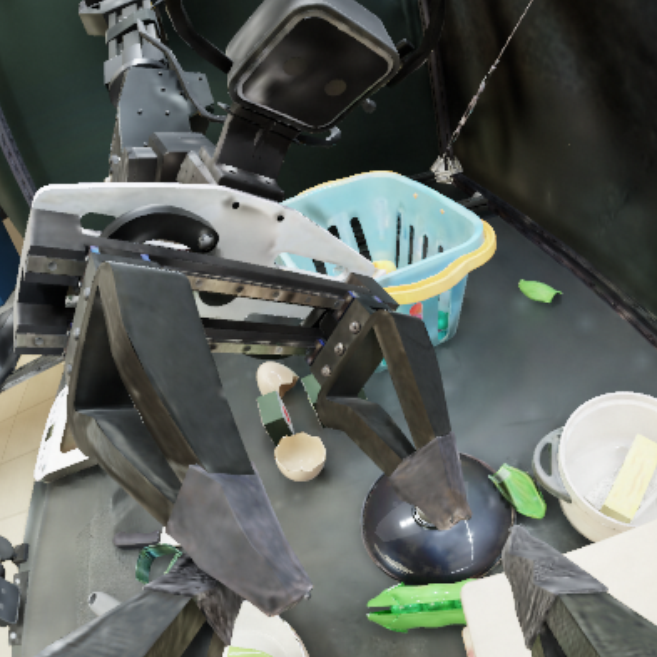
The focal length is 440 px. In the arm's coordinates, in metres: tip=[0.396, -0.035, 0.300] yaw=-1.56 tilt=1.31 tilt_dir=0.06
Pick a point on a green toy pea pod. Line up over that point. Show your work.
Green toy pea pod: at (432, 595)
Spot straight below the gripper: (433, 652)
Offset right in the image ≈ 0.002 m
Offset up in the image ≈ 0.036 m
Image right, in the arm's axes = (cos(yaw), sin(yaw)) = (cos(-1.56), sin(-1.56)) = (0.011, -1.000)
Image up, in the arm's axes = (-sin(yaw), cos(yaw)) = (1.000, 0.011)
Move = offset right × image right + offset up × image up = 0.002 × (0.011, -1.000) + 0.036 × (1.000, 0.011) = (0.036, -0.002) m
Goal = tip + move = (0.396, -0.035) + (0.036, -0.002) = (0.432, -0.037) m
Distance to move = √(0.036² + (-0.002)²) = 0.036 m
Lined up already (within 0.02 m)? 0.036 ≥ 0.02, so no
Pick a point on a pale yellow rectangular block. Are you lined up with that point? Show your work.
Pale yellow rectangular block: at (637, 467)
Spot straight below the gripper: (433, 652)
Offset right in the image ≈ 0.161 m
Offset up in the image ≈ 0.105 m
Image right, in the arm's axes = (cos(yaw), sin(yaw)) = (cos(-1.56), sin(-1.56)) = (0.011, -1.000)
Image up, in the arm's axes = (-sin(yaw), cos(yaw)) = (1.000, 0.011)
Move = offset right × image right + offset up × image up = 0.161 × (0.011, -1.000) + 0.105 × (1.000, 0.011) = (0.107, -0.160) m
Goal = tip + move = (0.396, -0.035) + (0.107, -0.160) = (0.503, -0.195) m
Distance to move = √(0.107² + (-0.160)²) = 0.192 m
Lined up (within 0.02 m)? 0.192 ≥ 0.02, so no
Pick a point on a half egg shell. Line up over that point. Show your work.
Half egg shell: at (295, 458)
Spot straight below the gripper: (433, 652)
Offset right in the image ≈ -0.114 m
Offset up in the image ≈ 0.168 m
Image right, in the arm's axes = (cos(yaw), sin(yaw)) = (cos(-1.56), sin(-1.56)) = (0.011, -1.000)
Image up, in the arm's axes = (-sin(yaw), cos(yaw)) = (1.000, 0.011)
Move = offset right × image right + offset up × image up = -0.114 × (0.011, -1.000) + 0.168 × (1.000, 0.011) = (0.167, 0.116) m
Goal = tip + move = (0.396, -0.035) + (0.167, 0.116) = (0.563, 0.081) m
Distance to move = √(0.167² + 0.116²) = 0.203 m
Lined up already (within 0.02 m)? 0.203 ≥ 0.02, so no
